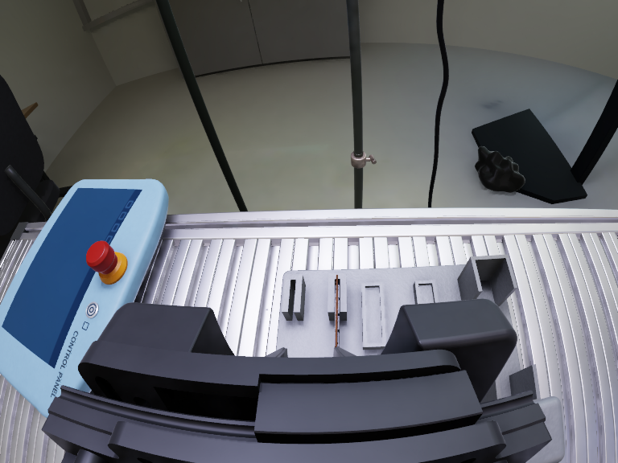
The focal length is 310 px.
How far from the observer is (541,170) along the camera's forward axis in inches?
53.46

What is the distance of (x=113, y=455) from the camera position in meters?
0.029

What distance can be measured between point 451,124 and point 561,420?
1931 millimetres

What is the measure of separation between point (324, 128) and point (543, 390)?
5.777 feet

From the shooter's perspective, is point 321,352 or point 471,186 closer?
point 321,352

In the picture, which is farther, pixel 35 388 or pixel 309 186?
pixel 309 186

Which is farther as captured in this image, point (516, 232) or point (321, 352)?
point (516, 232)

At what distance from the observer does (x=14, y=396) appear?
0.226 m

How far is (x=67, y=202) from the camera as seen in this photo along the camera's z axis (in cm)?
34.8

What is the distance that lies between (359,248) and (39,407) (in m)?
0.364

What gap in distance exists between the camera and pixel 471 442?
0.087 feet

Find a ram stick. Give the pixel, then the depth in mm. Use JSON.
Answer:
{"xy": [335, 325], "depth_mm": 222}

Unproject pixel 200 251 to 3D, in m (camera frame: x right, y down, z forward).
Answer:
(-0.120, 0.023, 0.328)

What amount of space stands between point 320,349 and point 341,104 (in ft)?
6.356

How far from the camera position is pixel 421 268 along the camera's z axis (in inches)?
10.75

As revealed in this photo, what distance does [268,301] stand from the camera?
0.289m

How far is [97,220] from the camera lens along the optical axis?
0.313m

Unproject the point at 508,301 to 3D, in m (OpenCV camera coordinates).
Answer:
(0.188, 0.066, 0.245)
